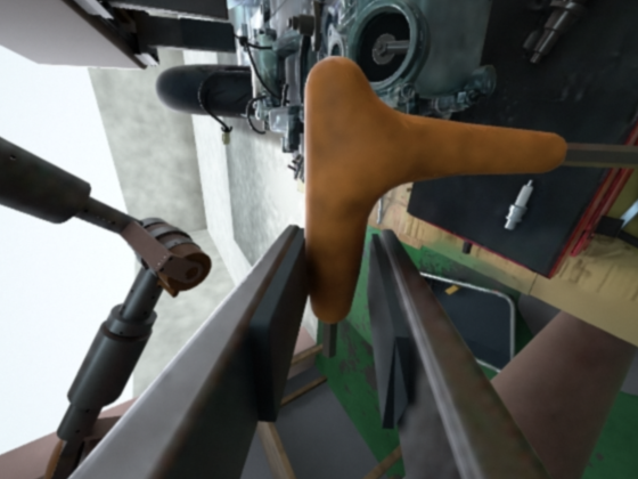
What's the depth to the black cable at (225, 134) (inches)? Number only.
21
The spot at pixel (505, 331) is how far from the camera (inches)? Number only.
44
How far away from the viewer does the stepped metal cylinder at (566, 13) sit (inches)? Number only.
8
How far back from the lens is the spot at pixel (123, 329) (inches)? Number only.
15
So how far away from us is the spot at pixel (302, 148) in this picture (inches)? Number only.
16
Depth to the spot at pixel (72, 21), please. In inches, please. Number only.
7
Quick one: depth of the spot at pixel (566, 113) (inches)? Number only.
10
